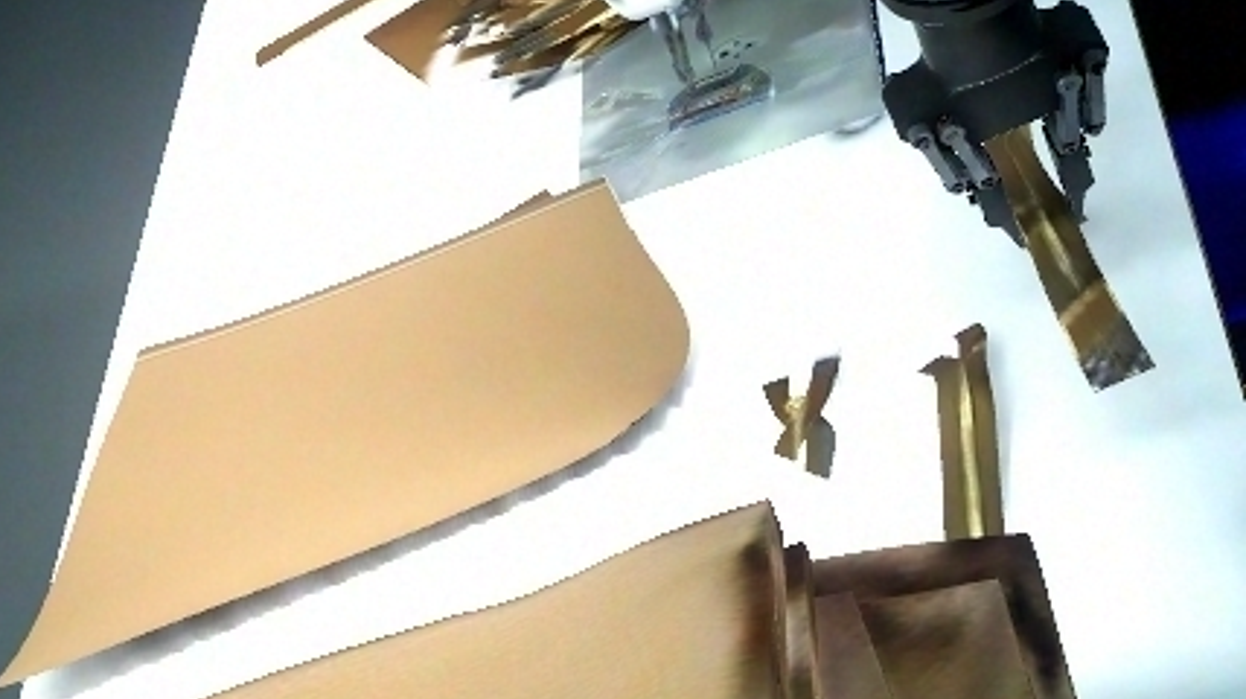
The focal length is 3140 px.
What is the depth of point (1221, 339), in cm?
135.4
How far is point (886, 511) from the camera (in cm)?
135.9
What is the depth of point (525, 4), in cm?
191.7
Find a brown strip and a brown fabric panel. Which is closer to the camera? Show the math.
Brown strip: pixel (1113, 342), depth ≈ 130.1 cm
Brown fabric panel: pixel (577, 333), depth ≈ 156.6 cm
Depths: 130.1 < 156.6
Closer: brown strip
